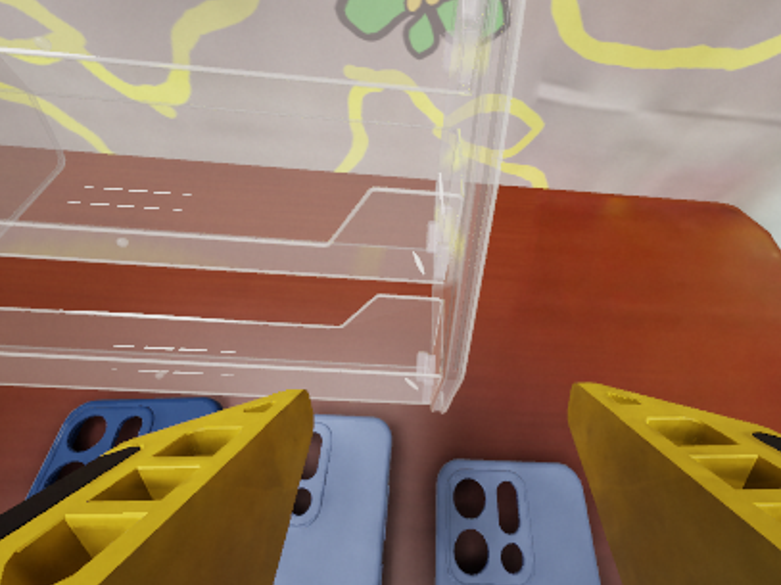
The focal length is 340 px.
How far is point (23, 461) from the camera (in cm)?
16.4
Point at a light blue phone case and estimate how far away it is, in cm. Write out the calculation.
Pixel: (545, 574)
Edge pixels: (435, 542), (592, 542)
Size in pixels = 592 − 435 = 157 px
Physical size ≈ 7.3 cm
Depth = focal length × physical size ÷ size in pixels = 340 × 7.3 ÷ 157 = 15.8 cm
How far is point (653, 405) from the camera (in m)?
0.074
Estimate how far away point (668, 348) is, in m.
0.223
